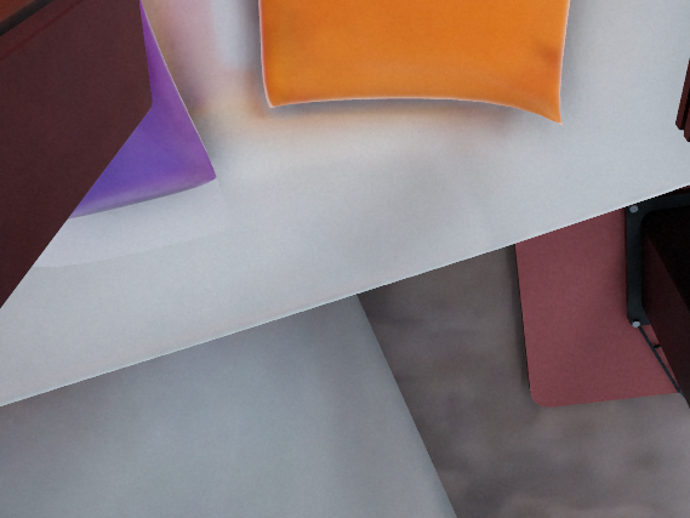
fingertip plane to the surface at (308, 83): 0.9 inches
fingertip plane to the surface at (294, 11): 0.9 inches
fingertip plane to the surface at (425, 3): 0.9 inches
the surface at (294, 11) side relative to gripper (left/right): Left
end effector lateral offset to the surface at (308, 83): Left: 0.8 inches
